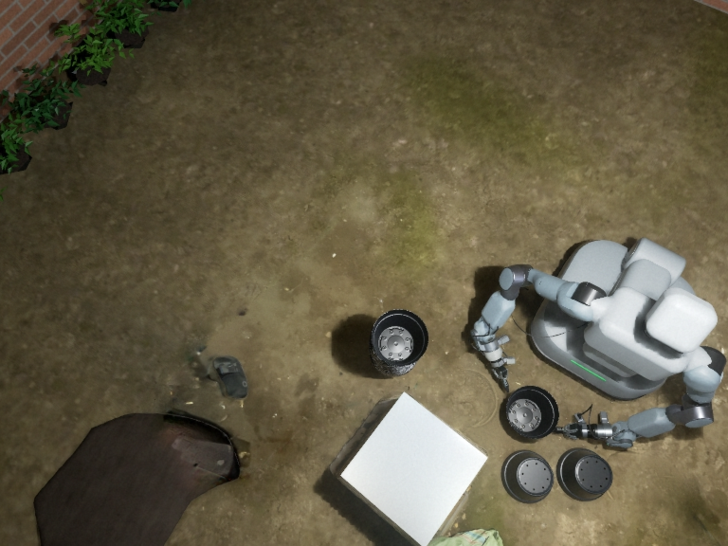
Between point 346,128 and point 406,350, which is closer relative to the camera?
point 406,350

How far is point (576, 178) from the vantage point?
2.897 m

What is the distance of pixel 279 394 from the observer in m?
2.591

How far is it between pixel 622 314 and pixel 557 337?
21.78 inches

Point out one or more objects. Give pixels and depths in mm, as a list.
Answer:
- black plastic pot (592,477): 2250 mm
- white topped block (377,462): 2122 mm

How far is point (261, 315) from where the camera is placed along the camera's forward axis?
273.0 centimetres

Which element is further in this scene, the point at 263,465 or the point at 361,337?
the point at 361,337

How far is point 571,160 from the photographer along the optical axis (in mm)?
2935

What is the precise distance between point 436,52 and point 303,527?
262.9cm

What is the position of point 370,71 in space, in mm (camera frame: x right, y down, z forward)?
(35, -1172, 3204)

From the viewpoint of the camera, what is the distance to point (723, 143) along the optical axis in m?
2.922

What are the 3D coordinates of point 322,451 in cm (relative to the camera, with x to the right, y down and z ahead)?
(-18.7, 80.8, 249.3)

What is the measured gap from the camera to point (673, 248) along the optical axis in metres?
2.723

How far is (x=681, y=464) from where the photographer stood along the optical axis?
7.853 ft

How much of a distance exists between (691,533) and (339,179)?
229.4 cm

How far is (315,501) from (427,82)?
229.5 cm

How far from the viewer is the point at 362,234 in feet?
9.354
